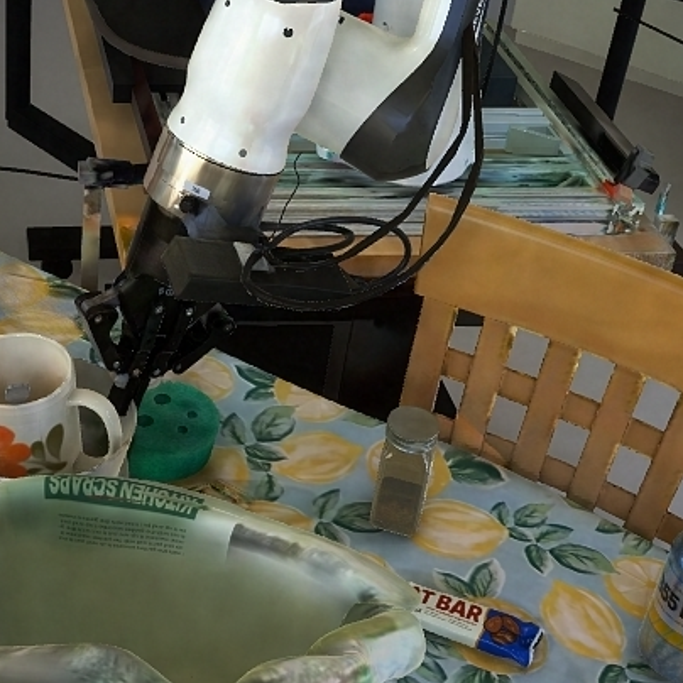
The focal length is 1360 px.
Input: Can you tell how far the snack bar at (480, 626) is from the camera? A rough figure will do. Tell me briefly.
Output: The snack bar at (480, 626) lies at roughly 106 centimetres from the camera.
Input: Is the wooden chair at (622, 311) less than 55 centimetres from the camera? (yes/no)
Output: no
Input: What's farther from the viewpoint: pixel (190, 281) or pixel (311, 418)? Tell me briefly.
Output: Given pixel (190, 281) and pixel (311, 418), the farther one from the lens is pixel (311, 418).
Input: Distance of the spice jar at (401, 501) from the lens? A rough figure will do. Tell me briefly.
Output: Seen from the camera, the spice jar at (401, 501) lies at a depth of 112 centimetres.
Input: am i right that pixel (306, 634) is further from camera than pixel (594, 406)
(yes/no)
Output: no
